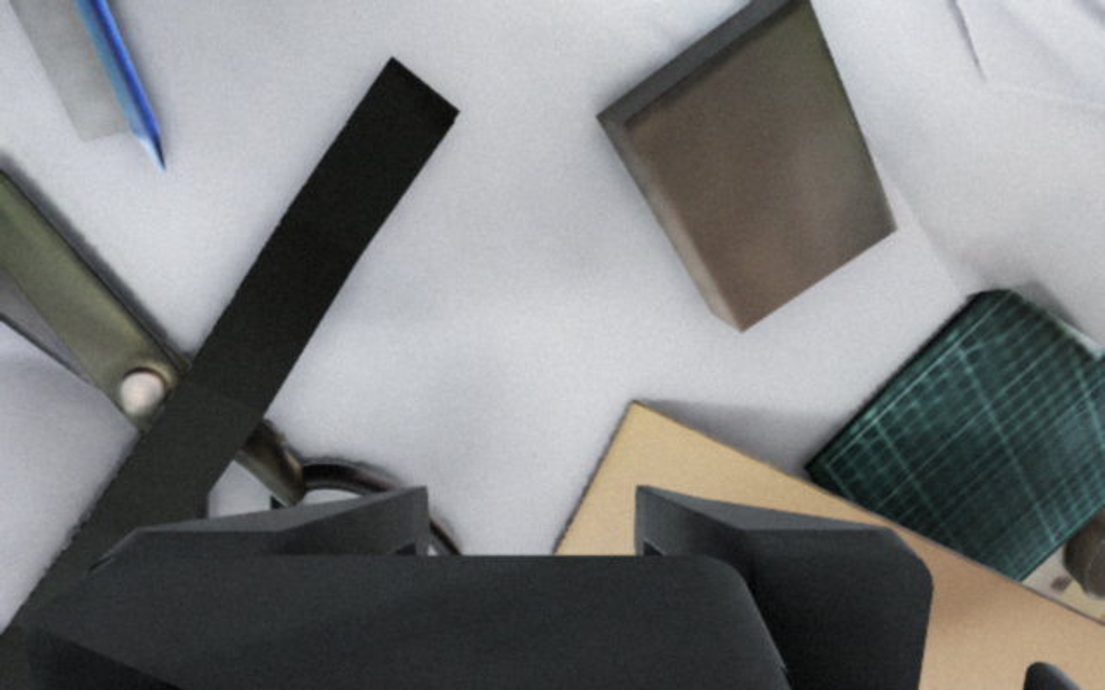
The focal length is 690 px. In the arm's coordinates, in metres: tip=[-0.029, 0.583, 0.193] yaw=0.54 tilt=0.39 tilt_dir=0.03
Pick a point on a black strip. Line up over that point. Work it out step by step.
Black strip: at (290, 257)
Where the gripper would land: (444, 347)
Gap right in the picture ≈ -0.044 m
Gap up in the picture ≈ 0.038 m
Picture right, in the arm's axes = (cos(yaw), sin(yaw)) = (cos(0.54), sin(0.54)) = (0.858, 0.514)
Picture up, in the arm's axes = (-sin(yaw), cos(yaw)) = (-0.514, 0.858)
Move = gap right × picture right + gap up × picture up = -0.044 × (0.858, 0.514) + 0.038 × (-0.514, 0.858) = (-0.057, 0.010) m
Target = tip + move = (-0.029, 0.583) + (-0.057, 0.010) = (-0.086, 0.593) m
Length of the move = √((-0.057)² + 0.010²) = 0.058 m
Lined up to begin with (within 0.02 m)? 0.058 ≥ 0.02, so no
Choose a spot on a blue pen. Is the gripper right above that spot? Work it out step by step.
Blue pen: at (106, 47)
Where the gripper would land: (444, 347)
Gap right in the picture ≈ -0.077 m
Gap up in the picture ≈ 0.094 m
Picture right, in the arm's axes = (cos(yaw), sin(yaw)) = (cos(0.54), sin(0.54)) = (0.858, 0.514)
Picture up, in the arm's axes = (-sin(yaw), cos(yaw)) = (-0.514, 0.858)
Move = gap right × picture right + gap up × picture up = -0.077 × (0.858, 0.514) + 0.094 × (-0.514, 0.858) = (-0.114, 0.041) m
Target = tip + move = (-0.029, 0.583) + (-0.114, 0.041) = (-0.143, 0.624) m
Length of the move = √((-0.114)² + 0.041²) = 0.121 m
Lined up (within 0.02 m)? 0.121 ≥ 0.02, so no
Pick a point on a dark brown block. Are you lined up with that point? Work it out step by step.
Dark brown block: at (774, 112)
Where the gripper would land: (444, 347)
Gap right in the picture ≈ 0.104 m
Gap up in the picture ≈ 0.074 m
Picture right, in the arm's axes = (cos(yaw), sin(yaw)) = (cos(0.54), sin(0.54)) = (0.858, 0.514)
Picture up, in the arm's axes = (-sin(yaw), cos(yaw)) = (-0.514, 0.858)
Move = gap right × picture right + gap up × picture up = 0.104 × (0.858, 0.514) + 0.074 × (-0.514, 0.858) = (0.051, 0.117) m
Target = tip + move = (-0.029, 0.583) + (0.051, 0.117) = (0.022, 0.700) m
Length of the move = √(0.051² + 0.117²) = 0.128 m
Lined up (within 0.02 m)? 0.128 ≥ 0.02, so no
